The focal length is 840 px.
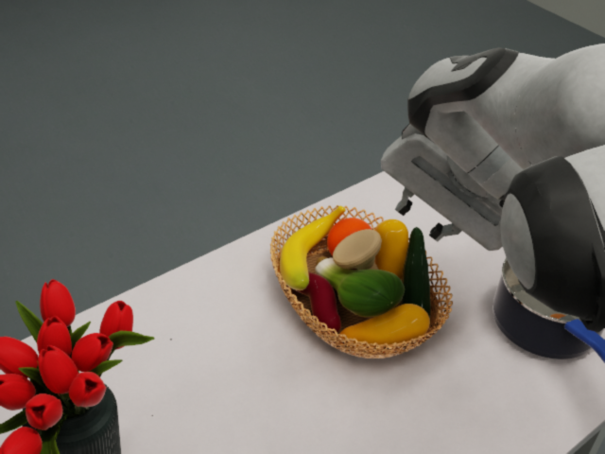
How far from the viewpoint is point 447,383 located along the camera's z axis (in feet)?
3.86

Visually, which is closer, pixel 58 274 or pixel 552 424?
pixel 552 424

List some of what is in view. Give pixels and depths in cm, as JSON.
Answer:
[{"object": "red flowers", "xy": [51, 405], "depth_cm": 74.6}, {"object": "woven tan basket", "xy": [333, 340], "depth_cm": 117.1}, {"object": "beige round mushroom", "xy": [364, 250], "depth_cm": 123.5}, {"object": "yellow banana", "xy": [296, 278], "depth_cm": 119.0}, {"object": "green vegetable", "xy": [387, 288], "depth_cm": 118.1}]

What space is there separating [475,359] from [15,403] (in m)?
0.68

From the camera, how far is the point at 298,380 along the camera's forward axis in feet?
3.80

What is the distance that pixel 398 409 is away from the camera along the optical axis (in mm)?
1135

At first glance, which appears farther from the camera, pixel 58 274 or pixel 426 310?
pixel 58 274

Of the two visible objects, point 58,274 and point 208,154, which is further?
point 208,154

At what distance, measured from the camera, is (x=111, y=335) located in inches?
31.75

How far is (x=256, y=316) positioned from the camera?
4.088ft

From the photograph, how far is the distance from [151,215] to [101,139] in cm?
44.8

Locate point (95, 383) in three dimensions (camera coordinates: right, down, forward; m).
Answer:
(-0.185, 0.139, 0.752)

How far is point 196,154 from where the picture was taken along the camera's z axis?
2.85 m

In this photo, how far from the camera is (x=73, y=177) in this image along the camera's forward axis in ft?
8.86

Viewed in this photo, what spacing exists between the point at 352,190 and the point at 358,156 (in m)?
1.44

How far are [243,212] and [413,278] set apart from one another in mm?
1439

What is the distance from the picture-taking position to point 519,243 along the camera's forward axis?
1.828 feet

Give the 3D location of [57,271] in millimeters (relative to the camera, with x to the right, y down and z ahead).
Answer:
(-686, 126, 2360)
